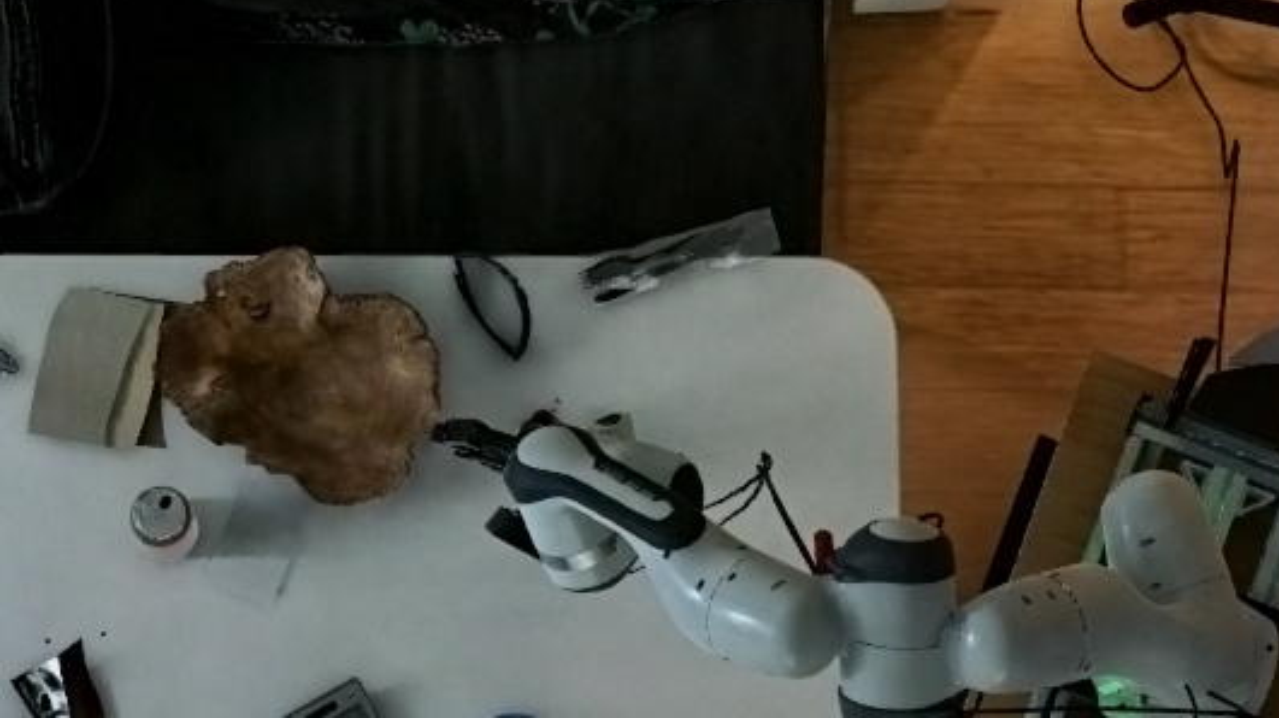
Measured across, the brown wooden bowl located at (364, 391) comes to 29cm.
From the white paper receipt located at (266, 552) to the brown wooden bowl located at (364, 391) it is 20cm.
From where the picture was taken, the brown wooden bowl located at (364, 391) is about 452cm away.
